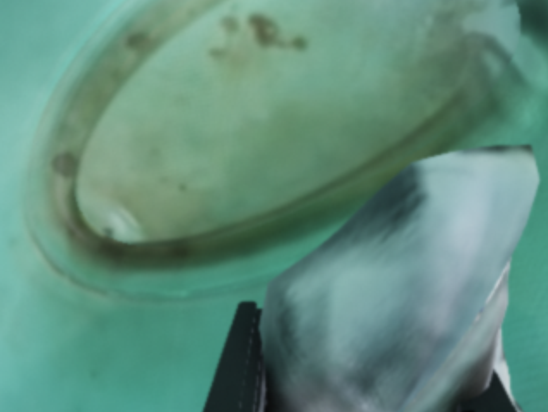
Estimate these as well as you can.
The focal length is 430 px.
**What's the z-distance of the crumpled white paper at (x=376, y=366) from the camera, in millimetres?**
57 millimetres

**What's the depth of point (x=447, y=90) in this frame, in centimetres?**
20.8 centimetres

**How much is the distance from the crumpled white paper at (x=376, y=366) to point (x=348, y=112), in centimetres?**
18.0 centimetres

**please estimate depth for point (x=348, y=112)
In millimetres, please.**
220 millimetres

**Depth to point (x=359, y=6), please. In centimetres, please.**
18.4 centimetres

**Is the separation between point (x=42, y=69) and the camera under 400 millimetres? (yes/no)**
yes

